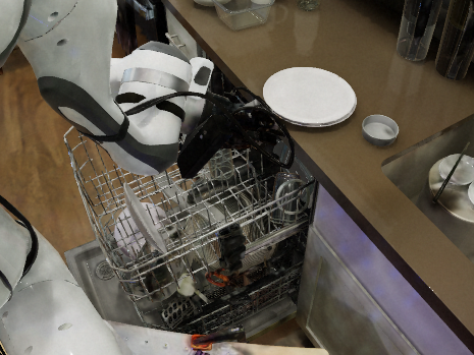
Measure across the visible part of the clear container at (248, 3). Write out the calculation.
Physical size ≈ 16.2 cm
Edge pixels: (218, 14), (273, 0)
Apparent size = sqrt((273 - 218)^2 + (14 - 0)^2) = 57 px
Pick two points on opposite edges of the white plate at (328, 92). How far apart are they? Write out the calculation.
Physical size ≈ 20.0 cm
Edge pixels: (263, 95), (354, 95)
Apparent size = 354 - 263 = 91 px
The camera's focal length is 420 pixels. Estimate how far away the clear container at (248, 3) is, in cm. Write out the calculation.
Depth = focal length * physical size / apparent size = 420 * 16.2 / 57 = 119.4 cm
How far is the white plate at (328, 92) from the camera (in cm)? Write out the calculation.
Depth = focal length * physical size / apparent size = 420 * 20.0 / 91 = 92.3 cm
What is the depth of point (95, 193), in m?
1.82
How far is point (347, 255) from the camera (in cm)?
85.6
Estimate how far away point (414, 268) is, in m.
0.65
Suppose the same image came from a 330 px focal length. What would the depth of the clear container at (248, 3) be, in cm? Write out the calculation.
Depth = focal length * physical size / apparent size = 330 * 16.2 / 57 = 93.8 cm
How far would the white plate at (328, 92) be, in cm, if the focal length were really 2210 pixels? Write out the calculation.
Depth = focal length * physical size / apparent size = 2210 * 20.0 / 91 = 485.7 cm
